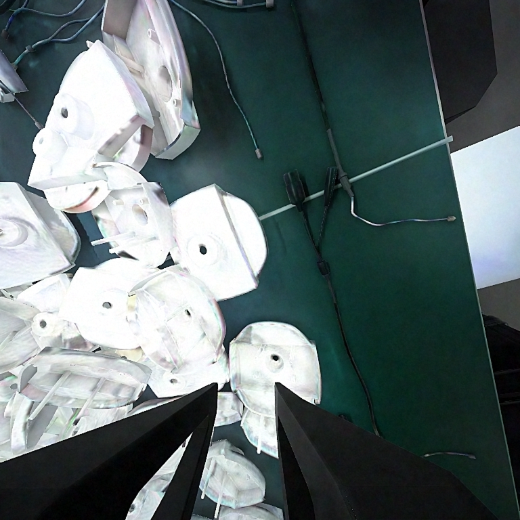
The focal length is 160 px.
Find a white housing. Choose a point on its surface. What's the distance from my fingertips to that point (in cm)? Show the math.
Where the fingertips would meet: pixel (246, 395), depth ≈ 8.6 cm
White housing: pixel (93, 115), depth ≈ 14.1 cm
Forward = object depth - fingertip depth = 14.1 - 8.6 = 5.5 cm
Right of the fingertips ≈ -13.8 cm
Down from the fingertips ≈ -19.9 cm
Straight-line distance = √(forward² + right² + down²) = √(5.5² + (-13.8)² + (-19.9)²) = 24.8 cm
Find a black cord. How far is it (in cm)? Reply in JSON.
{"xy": [294, 198], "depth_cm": 16.4}
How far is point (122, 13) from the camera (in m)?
0.138
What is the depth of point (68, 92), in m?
0.142
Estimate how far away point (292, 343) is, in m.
0.193
